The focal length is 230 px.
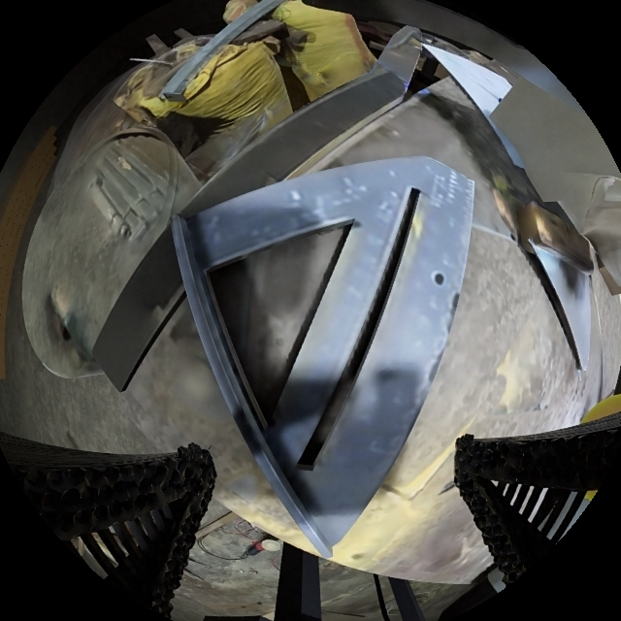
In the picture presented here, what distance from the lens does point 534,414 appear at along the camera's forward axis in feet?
0.31

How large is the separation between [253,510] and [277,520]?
1.4cm

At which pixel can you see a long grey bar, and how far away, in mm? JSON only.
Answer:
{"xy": [182, 91], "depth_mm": 277}

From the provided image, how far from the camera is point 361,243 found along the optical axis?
95 millimetres

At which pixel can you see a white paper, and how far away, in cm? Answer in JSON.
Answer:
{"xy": [486, 113], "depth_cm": 11.8}

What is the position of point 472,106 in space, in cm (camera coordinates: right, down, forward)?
(15.5, -19.6, 12.3)

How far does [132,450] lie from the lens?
0.86 m

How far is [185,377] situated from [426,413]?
11.8cm

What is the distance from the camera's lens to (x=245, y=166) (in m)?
0.12

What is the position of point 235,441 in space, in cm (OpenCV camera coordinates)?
(-3.6, 6.2, 9.5)

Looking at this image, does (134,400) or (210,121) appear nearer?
(134,400)

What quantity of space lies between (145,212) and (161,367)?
0.24 m

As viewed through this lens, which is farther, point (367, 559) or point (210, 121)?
point (210, 121)

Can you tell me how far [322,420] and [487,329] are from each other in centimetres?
9.9

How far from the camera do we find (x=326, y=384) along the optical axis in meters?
0.09

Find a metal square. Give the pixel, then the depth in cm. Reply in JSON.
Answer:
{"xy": [373, 195], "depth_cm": 9.9}

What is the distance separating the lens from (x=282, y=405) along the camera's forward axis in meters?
0.09

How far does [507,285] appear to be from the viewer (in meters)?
0.10

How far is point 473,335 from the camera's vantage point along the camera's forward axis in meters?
0.10

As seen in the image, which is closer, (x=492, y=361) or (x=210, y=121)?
(x=492, y=361)
